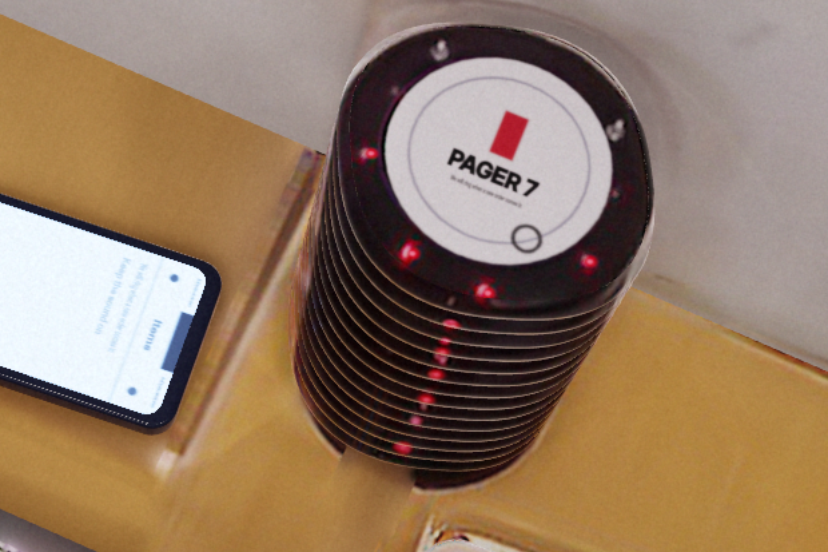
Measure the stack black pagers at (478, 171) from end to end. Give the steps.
Physical size ~ 9.8 cm
Endpoints: (339, 171), (651, 171)
Size in the image = 651 - 339 = 312 px
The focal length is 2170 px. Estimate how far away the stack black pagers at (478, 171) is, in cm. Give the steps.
Distance from the camera = focal length * physical size / size in the image = 2170 * 9.8 / 312 = 68.2 cm
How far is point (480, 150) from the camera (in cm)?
67.9
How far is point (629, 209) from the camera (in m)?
0.676
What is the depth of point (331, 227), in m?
0.710
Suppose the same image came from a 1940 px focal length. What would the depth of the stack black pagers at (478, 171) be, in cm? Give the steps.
Distance from the camera = focal length * physical size / size in the image = 1940 * 9.8 / 312 = 60.9 cm
